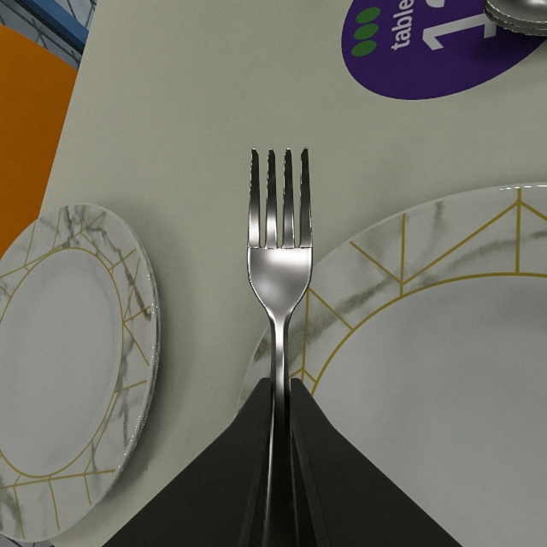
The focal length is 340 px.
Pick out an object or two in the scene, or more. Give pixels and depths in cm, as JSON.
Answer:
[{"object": "metal fork", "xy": [276, 266], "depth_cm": 12.9}]

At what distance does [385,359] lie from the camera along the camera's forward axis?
0.543ft

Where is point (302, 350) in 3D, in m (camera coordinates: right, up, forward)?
(0.015, -0.040, 0.175)

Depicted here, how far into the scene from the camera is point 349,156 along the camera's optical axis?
0.206 meters

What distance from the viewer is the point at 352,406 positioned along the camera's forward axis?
0.551 ft

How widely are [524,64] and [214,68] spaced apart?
22.1 centimetres

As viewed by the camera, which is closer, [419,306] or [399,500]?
[399,500]

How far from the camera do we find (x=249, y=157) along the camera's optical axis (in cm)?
24.4

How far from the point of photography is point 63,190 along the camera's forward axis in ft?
1.164

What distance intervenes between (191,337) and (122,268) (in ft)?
0.241

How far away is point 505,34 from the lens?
0.585ft

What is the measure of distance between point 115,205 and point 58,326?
0.381ft

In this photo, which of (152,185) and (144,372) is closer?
(144,372)

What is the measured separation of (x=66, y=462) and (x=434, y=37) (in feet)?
1.197

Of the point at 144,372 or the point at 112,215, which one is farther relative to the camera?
the point at 112,215

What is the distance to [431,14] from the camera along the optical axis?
0.201 m

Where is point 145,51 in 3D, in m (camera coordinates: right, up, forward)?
(-0.129, 0.223, 0.338)

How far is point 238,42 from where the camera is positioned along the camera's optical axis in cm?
27.6
